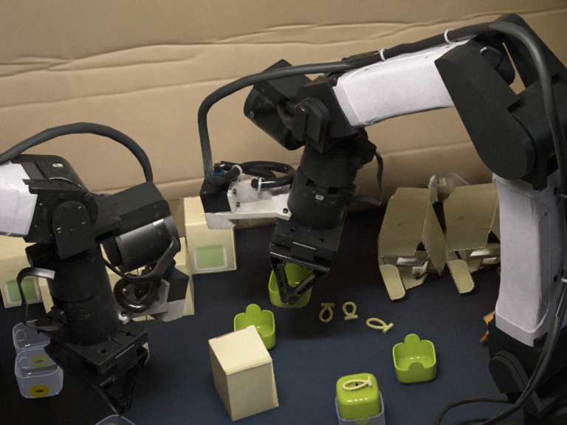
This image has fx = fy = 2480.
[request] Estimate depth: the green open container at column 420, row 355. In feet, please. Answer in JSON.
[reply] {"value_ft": 8}
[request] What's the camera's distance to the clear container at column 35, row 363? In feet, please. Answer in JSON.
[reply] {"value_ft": 8}
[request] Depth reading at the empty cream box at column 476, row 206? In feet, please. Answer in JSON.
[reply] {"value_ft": 9}
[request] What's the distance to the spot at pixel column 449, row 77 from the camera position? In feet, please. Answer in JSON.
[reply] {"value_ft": 7}
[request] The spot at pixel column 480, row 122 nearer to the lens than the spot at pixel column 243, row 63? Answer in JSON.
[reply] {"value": true}
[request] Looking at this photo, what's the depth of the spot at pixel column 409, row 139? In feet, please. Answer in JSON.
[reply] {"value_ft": 9}
